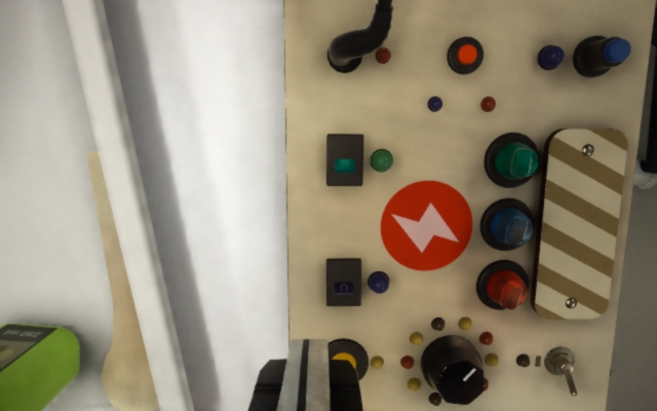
the black cable at <356, 45> horizontal offset from tool tip:
right: 15 millimeters
horizontal and vertical TCP correction for the point at <353, 78>:
right: 16 millimeters, up: 86 millimeters
gripper advance needed to reach the black cable at <356, 45>:
50 millimeters
the point at <3, 150> horizontal side vs hand:
left
vertical aim offset for the black cable at <356, 45>, gripper frame:
up: 94 millimeters
the point at <3, 150> offset from the gripper tips along pointing direction:
95 millimeters
alignment offset from the gripper axis to the point at <414, 391>:
right: 45 millimeters, down: 55 millimeters
remaining stroke from the fingertips to the point at <414, 391>:
75 millimeters
